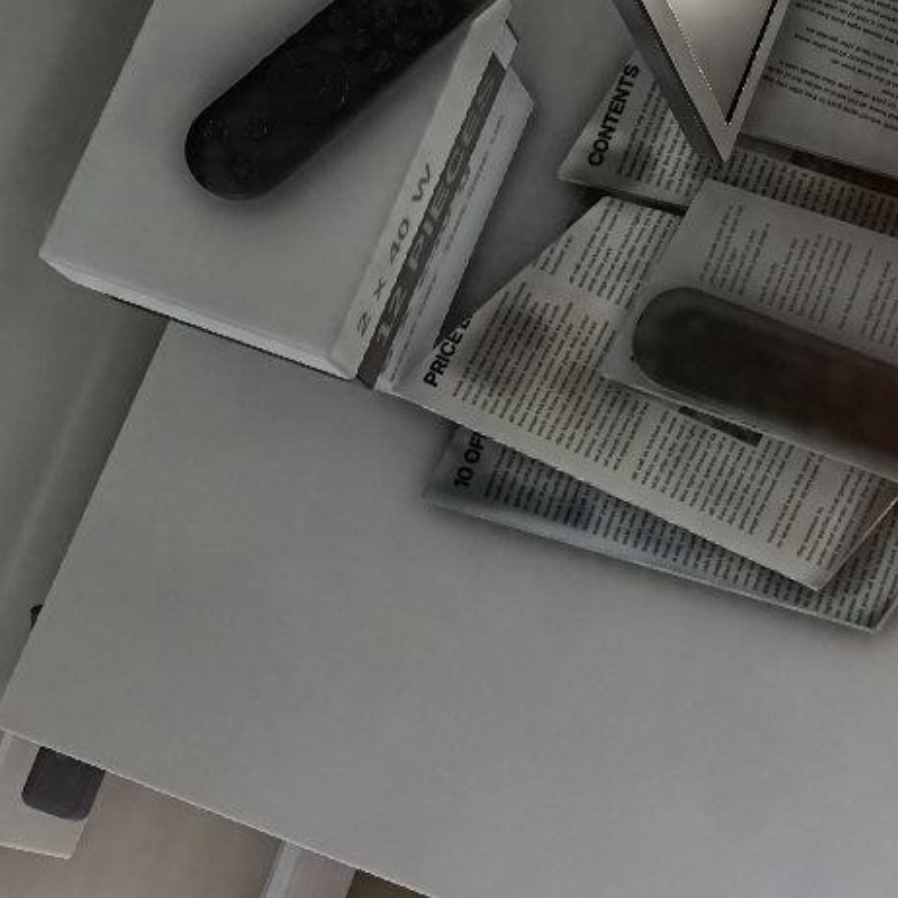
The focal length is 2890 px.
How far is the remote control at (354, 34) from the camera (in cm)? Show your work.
Actual size ≈ 3.9 cm
Endpoints: (329, 4), (397, 85)
Size in pixels = √((397 − 329)² + (85 − 4)²) = 106 px
Depth = focal length × actual size / size in pixels = 2890 × 3.9 / 106 = 106.3 cm
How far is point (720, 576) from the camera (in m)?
1.091
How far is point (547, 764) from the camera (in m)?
1.088
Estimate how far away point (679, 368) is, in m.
1.081
